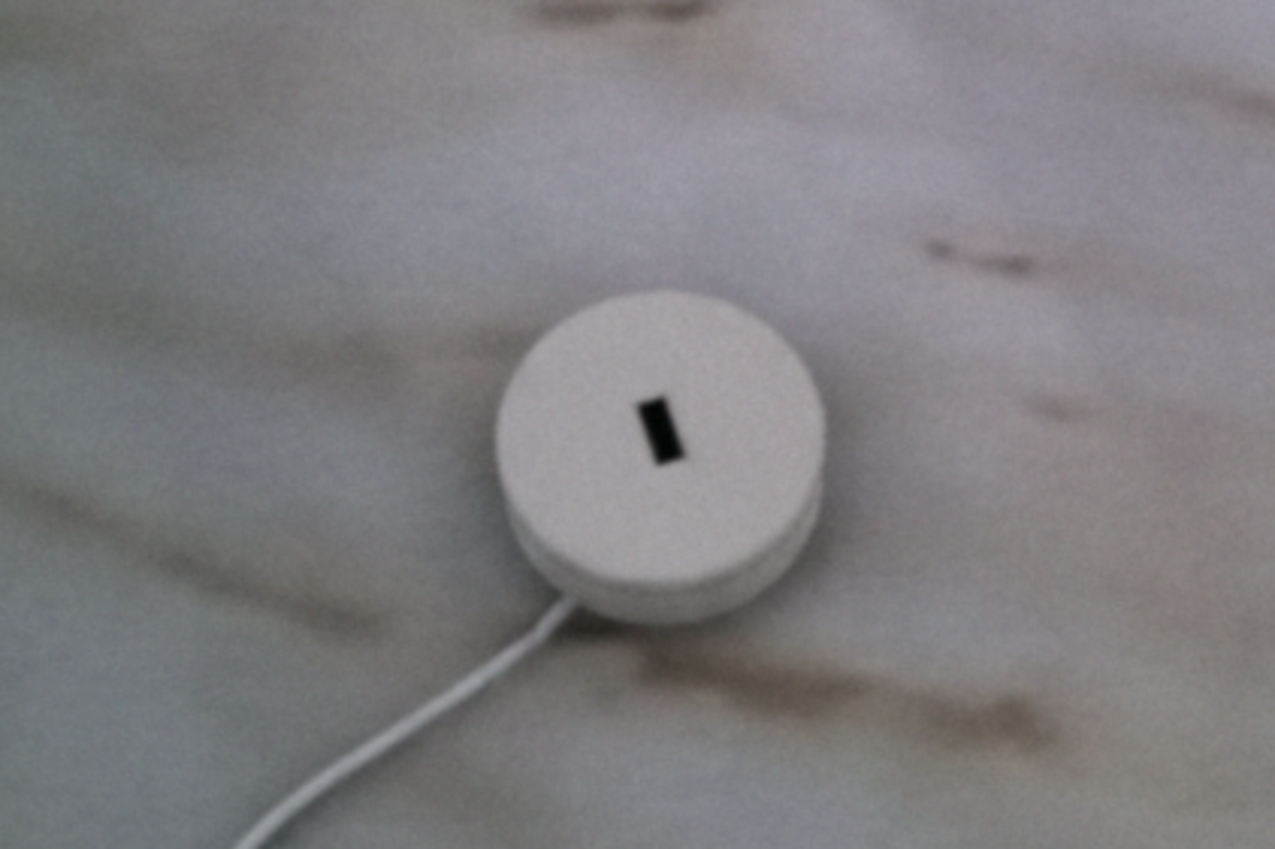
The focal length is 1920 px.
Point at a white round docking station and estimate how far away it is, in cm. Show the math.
Position in the image: (669, 497)
Edge pixels: (660, 290), (660, 625)
Span in the image = 625 - 290 = 335 px
Physical span: about 6.2 cm
Depth = focal length * physical span / span in the image = 1920 * 6.2 / 335 = 35.5 cm
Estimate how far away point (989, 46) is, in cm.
42.2
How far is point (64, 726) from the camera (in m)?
0.338
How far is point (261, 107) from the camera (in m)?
0.403
